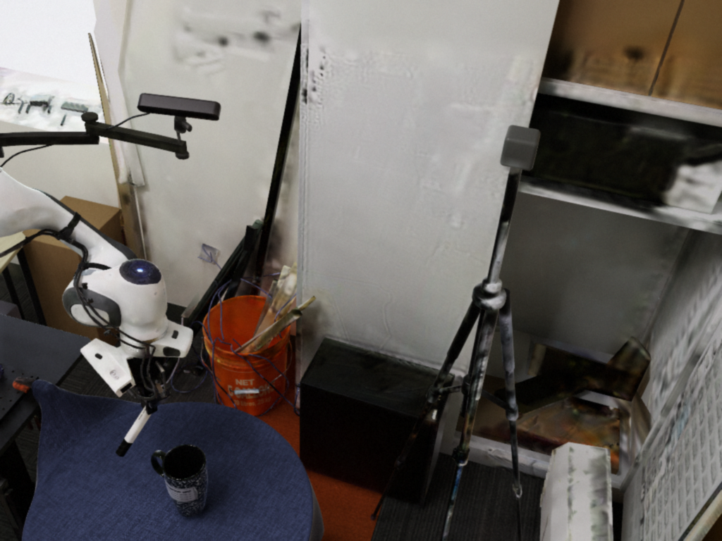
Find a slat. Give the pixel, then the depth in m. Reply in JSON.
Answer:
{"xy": [257, 345], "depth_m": 2.391}

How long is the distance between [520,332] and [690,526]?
141.1 centimetres

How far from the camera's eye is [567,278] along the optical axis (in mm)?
2769

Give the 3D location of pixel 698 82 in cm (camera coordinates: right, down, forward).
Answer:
(76.2, -42.4, 160.9)

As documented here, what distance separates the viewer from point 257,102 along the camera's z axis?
2.256 meters

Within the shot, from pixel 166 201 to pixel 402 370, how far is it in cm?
108.6

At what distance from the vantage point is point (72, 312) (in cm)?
125.7

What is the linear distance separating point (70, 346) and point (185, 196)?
0.939m

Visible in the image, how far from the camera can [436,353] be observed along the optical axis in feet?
7.455

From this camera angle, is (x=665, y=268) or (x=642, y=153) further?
(x=665, y=268)

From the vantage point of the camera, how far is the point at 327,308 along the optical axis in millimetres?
2293

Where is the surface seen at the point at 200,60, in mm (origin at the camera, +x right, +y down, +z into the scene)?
(-500, -654, 2223)

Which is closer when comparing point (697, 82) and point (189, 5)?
point (697, 82)

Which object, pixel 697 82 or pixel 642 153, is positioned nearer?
pixel 697 82

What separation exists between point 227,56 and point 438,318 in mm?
1033

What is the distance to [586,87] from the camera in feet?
5.500

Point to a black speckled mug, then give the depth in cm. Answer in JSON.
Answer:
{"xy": [184, 480], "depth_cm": 142.3}

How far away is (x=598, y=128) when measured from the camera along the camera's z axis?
1.745m

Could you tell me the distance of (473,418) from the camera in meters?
1.635
